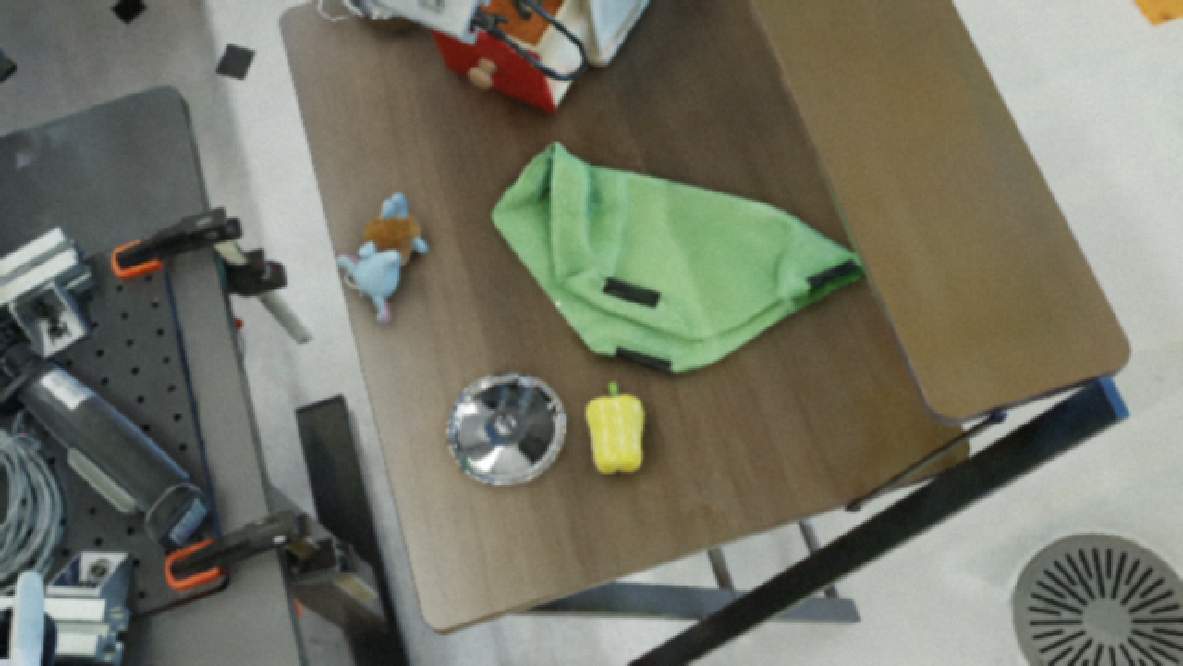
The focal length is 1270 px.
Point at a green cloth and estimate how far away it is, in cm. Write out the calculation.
Position in the image: (597, 265)
Edges: (495, 224), (794, 311)
Apparent size = √((794 - 495)² + (311 - 224)²) = 311 px
Real size ≈ 27.0 cm
Depth = focal length · real size / apparent size = 1270 · 27.0 / 311 = 110.3 cm
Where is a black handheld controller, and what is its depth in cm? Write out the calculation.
Position in the image: (98, 433)
Edges: (69, 464), (114, 409)
Apparent size = √((114 - 69)² + (464 - 409)²) = 71 px
Real size ≈ 5.0 cm
Depth = focal length · real size / apparent size = 1270 · 5.0 / 71 = 89.4 cm
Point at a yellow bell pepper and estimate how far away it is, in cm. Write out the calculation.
Position in the image: (614, 446)
Edges: (614, 383), (614, 471)
Apparent size = 471 - 383 = 88 px
Real size ≈ 7.1 cm
Depth = focal length · real size / apparent size = 1270 · 7.1 / 88 = 102.5 cm
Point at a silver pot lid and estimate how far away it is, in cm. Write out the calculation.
Position in the image: (501, 428)
Edges: (447, 429), (565, 429)
Apparent size = 565 - 447 = 118 px
Real size ≈ 9.7 cm
Depth = focal length · real size / apparent size = 1270 · 9.7 / 118 = 104.4 cm
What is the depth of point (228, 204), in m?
1.973
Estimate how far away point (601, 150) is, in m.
1.137
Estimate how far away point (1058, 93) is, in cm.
190.8
